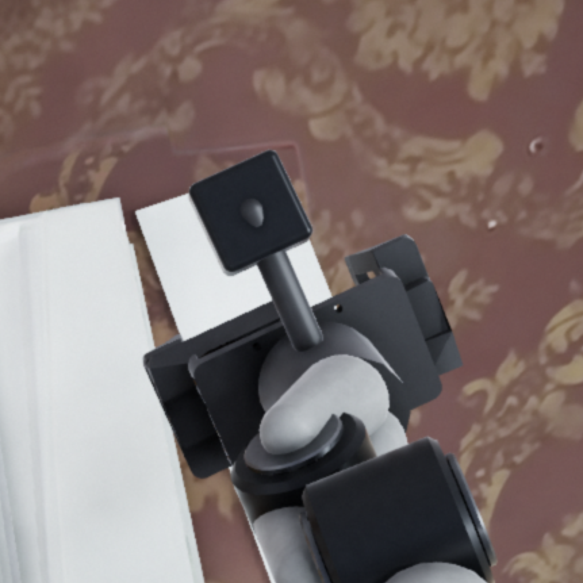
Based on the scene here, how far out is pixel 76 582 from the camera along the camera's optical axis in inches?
44.21

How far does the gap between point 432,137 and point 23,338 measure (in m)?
0.265

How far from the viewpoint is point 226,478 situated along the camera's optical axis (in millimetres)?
1181

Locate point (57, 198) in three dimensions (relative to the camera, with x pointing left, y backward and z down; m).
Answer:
(0.133, -1.247, -0.053)

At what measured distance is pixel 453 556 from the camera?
808mm

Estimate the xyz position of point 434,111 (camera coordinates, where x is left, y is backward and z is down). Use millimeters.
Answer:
(-83, -1265, -104)

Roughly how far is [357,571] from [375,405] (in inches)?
4.74

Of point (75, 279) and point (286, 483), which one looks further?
point (75, 279)

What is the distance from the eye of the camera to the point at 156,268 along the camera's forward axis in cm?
122.6

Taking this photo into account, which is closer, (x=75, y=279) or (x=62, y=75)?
(x=75, y=279)

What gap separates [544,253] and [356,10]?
18.8 cm

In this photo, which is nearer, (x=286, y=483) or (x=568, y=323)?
(x=286, y=483)

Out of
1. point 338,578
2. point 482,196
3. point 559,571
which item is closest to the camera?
point 338,578

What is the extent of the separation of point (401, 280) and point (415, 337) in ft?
0.110

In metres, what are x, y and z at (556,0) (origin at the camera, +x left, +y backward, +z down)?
(-0.156, -1.292, -0.172)

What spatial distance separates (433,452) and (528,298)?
0.409 meters

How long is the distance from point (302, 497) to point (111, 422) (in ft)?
1.102

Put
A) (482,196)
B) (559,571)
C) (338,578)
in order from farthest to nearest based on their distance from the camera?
(482,196), (559,571), (338,578)

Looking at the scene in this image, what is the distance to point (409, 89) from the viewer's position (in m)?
1.270

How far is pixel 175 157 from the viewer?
4.119 ft

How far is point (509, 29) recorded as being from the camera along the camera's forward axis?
128.5 centimetres

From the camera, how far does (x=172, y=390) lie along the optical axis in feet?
3.229

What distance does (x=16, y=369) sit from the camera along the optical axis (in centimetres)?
116.8
